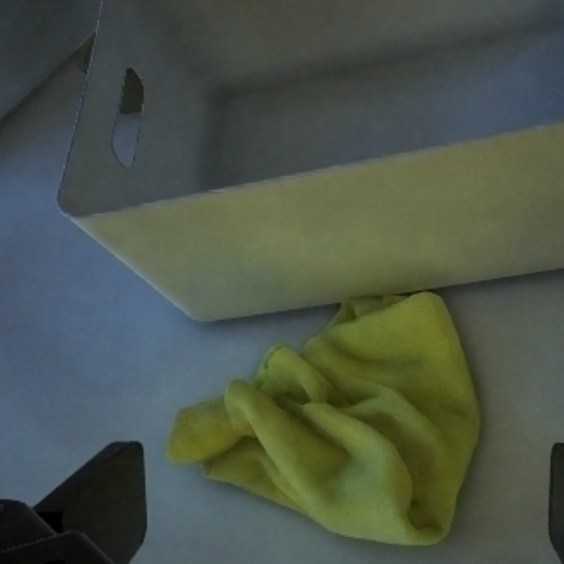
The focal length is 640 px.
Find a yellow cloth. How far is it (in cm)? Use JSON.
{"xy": [306, 434], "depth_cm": 41.2}
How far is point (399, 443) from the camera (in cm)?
42.5
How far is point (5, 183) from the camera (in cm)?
69.0
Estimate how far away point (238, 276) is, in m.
0.458
